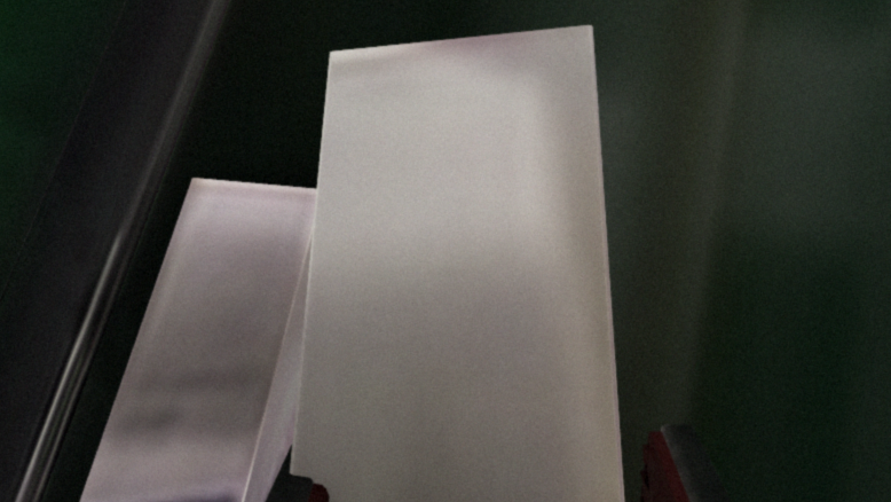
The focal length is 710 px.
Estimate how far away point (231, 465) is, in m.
0.21
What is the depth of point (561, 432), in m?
0.10
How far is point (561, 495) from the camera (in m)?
0.10
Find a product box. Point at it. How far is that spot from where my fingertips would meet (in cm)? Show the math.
Where the fingertips would meet: at (496, 470), depth ~ 12.1 cm
Product box: at (450, 251), depth ~ 11.5 cm
Ahead = object depth - fingertip depth = 11.5 - 12.1 = -0.6 cm
Right of the fingertips ~ -0.7 cm
Down from the fingertips ~ -3.7 cm
Distance = sqrt(ahead**2 + right**2 + down**2) = sqrt((-0.6)**2 + (-0.7)**2 + (-3.7)**2) = 3.8 cm
